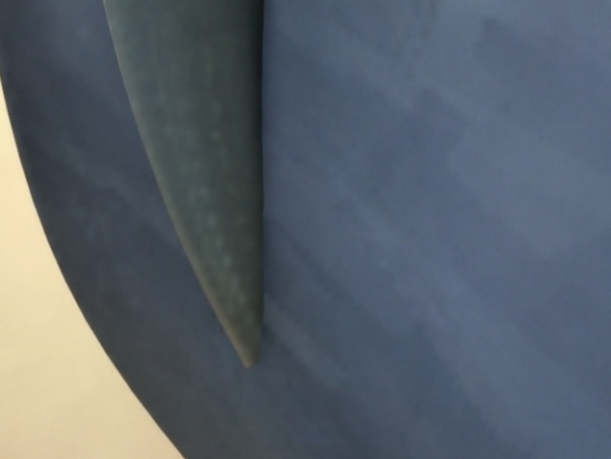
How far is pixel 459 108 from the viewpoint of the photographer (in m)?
0.136

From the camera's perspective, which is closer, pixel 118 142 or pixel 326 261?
pixel 326 261

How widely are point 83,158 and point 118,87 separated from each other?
0.033 meters

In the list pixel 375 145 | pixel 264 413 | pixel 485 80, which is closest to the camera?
pixel 485 80

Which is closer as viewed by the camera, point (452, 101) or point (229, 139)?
point (452, 101)

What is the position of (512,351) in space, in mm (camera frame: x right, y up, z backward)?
(32, -19, -145)

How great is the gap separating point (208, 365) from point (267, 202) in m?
0.077

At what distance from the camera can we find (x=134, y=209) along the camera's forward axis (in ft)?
0.744

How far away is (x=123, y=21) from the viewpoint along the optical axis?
15.1 cm

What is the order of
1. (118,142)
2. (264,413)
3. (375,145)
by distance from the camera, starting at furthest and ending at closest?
(264,413) > (118,142) > (375,145)

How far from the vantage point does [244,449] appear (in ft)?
0.856

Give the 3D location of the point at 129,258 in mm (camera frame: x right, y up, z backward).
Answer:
(-46, -7, -244)

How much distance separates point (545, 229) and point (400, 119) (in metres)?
0.029

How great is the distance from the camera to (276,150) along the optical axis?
17.4 centimetres

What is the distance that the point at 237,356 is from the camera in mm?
230

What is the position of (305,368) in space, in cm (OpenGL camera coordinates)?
(0.0, -3.0, -20.4)

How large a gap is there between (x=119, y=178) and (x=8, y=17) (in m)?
0.043

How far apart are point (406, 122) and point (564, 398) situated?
0.157 ft

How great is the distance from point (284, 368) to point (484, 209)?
3.42 inches

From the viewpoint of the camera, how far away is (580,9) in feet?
0.379

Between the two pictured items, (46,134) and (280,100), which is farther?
(46,134)

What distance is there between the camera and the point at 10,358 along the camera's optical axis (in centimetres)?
98.8

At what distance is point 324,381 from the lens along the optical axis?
0.200m
